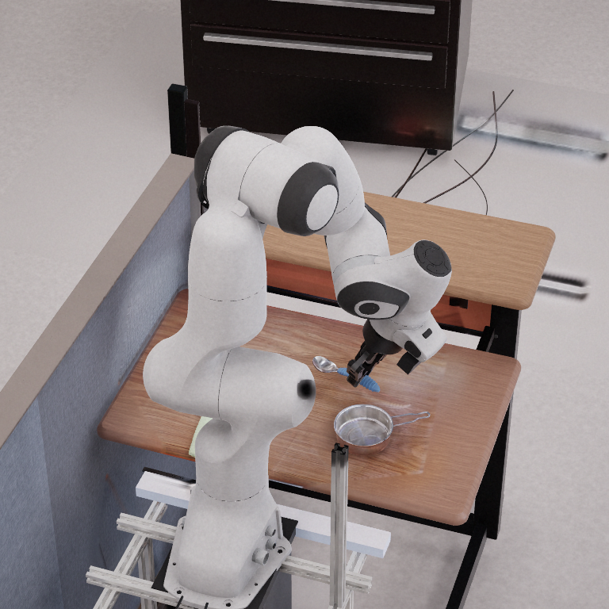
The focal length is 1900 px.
I'm trying to figure out if the silver metal pan at <370, 422> or the spot at pixel <192, 323> is closer to the camera. Which? the spot at pixel <192, 323>
So how far away from us is the spot at pixel <528, 547> in this picture? 3.84 meters
Please give distance of the silver metal pan at <370, 422> from the spot at pixel <607, 595>. 0.81 meters
Estimate how far the spot at pixel <254, 477> lies from the spot at pixel <528, 547> in the physical scene. 1.14 meters
What's the distance to the spot at pixel <254, 477> from the camera position? 2.86 meters
Next: depth of the spot at pixel <607, 595> minus depth of the spot at pixel <374, 219>. 0.75 meters
